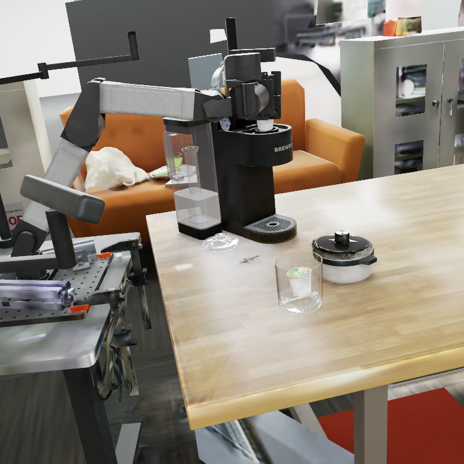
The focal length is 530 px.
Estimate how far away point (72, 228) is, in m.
2.84
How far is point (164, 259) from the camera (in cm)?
128.0
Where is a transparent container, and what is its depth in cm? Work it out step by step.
Pixel: (296, 293)
Endpoints: (298, 250), (298, 314)
Apparent size = 314 - 250 = 64 px
Real size ≈ 12.6 cm
Distance from the camera = focal length · real size / apparent size = 530 · 12.6 / 64 = 104.3 cm
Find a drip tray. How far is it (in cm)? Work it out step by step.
Pixel: (266, 231)
Endpoints: (243, 232), (296, 226)
Apparent size = √((296 - 243)² + (232 - 226)²) = 53 px
Real size ≈ 13.5 cm
Distance from the camera = focal length · real size / apparent size = 530 · 13.5 / 53 = 135.0 cm
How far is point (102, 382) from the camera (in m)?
1.10
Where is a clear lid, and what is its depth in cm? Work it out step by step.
Pixel: (229, 243)
Endpoints: (203, 242), (239, 242)
Apparent size = 239 - 203 = 36 px
Real size ≈ 9.3 cm
Distance from the camera = focal length · real size / apparent size = 530 · 9.3 / 36 = 136.9 cm
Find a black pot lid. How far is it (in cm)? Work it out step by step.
Pixel: (335, 248)
Endpoints: (311, 244), (372, 244)
Apparent size = 372 - 311 = 61 px
Real size ≈ 12.3 cm
Distance from the camera = focal length · real size / apparent size = 530 · 12.3 / 61 = 106.9 cm
